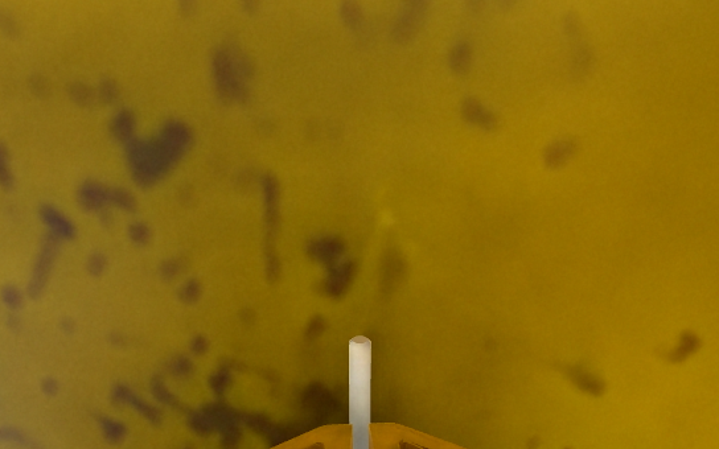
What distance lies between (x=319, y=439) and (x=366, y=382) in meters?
0.011

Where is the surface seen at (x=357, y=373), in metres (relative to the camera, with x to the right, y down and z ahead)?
(0.000, 0.023, 0.084)

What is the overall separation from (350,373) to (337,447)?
0.037 ft

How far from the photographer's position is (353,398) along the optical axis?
0.282ft

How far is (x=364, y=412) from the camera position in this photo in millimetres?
87

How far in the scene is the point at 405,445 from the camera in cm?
8.0

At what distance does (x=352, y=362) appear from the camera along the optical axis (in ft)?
0.277

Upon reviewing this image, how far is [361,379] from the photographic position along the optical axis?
0.278ft

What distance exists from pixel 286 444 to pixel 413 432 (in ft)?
0.062

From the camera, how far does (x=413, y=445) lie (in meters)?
0.079

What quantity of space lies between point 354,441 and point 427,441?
1.4 cm

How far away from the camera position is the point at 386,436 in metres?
0.082

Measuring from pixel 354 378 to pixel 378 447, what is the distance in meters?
0.011

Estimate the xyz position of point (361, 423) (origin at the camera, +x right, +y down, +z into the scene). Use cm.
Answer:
(0.0, 3.2, 8.7)

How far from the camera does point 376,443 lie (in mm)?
80

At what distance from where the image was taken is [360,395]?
0.281ft

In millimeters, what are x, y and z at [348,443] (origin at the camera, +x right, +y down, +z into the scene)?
(-2, 32, 80)
